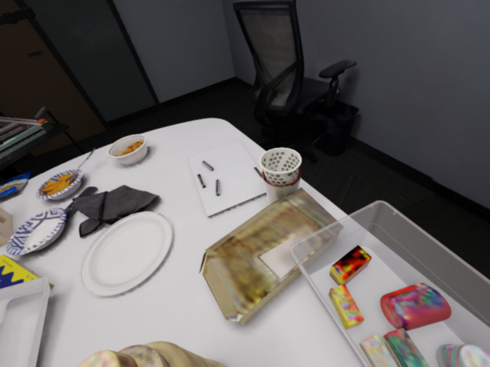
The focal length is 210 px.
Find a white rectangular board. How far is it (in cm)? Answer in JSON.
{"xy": [247, 185], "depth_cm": 61.3}
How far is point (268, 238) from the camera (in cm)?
41.0
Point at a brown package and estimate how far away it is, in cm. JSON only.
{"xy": [258, 253], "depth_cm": 39.4}
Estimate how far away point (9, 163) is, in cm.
81.3
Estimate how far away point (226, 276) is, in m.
0.374
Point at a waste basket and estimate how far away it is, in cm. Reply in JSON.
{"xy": [330, 120], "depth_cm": 155.7}
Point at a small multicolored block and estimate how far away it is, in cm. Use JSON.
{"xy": [349, 266], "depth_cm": 37.6}
